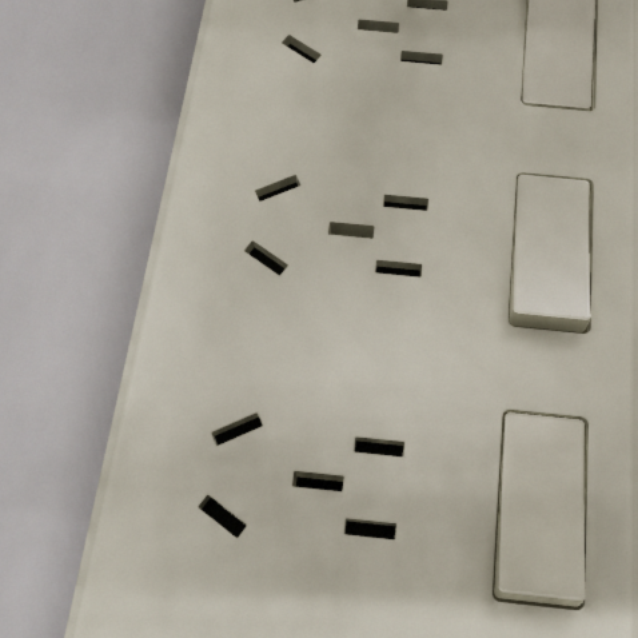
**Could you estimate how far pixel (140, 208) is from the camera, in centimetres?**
19.7 centimetres

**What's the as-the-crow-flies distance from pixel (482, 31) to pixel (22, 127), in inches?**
4.0 inches

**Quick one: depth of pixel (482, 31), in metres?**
0.174 metres

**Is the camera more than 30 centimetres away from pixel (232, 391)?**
Nope

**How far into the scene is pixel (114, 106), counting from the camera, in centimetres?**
20.6 centimetres

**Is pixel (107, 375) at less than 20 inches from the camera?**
Yep

